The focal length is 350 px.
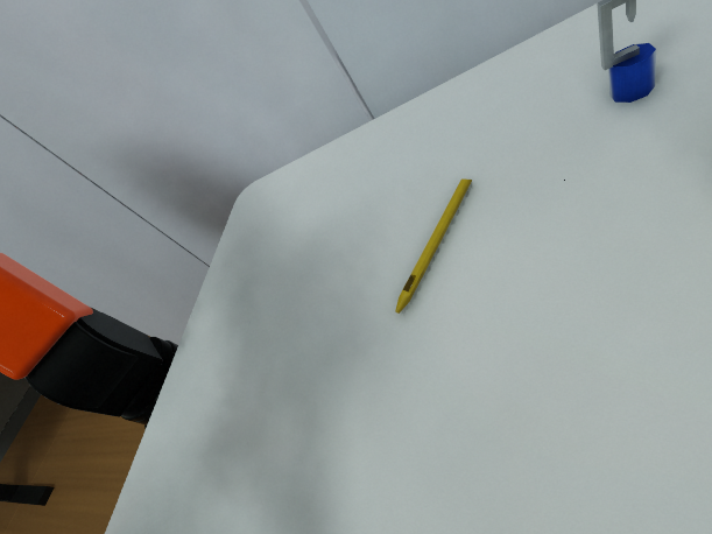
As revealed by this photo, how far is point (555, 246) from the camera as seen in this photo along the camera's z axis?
0.195 meters

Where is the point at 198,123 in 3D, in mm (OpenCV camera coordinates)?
(-192, -176, 407)

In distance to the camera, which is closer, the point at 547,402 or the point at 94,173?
the point at 547,402

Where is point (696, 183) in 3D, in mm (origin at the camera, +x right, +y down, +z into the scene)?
(163, -41, 177)

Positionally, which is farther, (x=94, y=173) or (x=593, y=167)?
(x=94, y=173)

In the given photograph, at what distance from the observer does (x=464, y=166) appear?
0.873 feet

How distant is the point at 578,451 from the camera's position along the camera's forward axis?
0.473 ft

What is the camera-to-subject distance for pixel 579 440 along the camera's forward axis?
5.74 inches

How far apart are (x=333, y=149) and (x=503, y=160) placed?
200 mm

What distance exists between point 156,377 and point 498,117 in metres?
0.374

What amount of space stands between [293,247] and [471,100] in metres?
0.206

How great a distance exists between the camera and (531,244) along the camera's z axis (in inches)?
7.97

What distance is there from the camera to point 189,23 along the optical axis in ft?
1.057

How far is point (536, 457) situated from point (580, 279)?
86 mm

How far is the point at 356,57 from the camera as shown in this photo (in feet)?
1.125

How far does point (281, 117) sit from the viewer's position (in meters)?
0.397
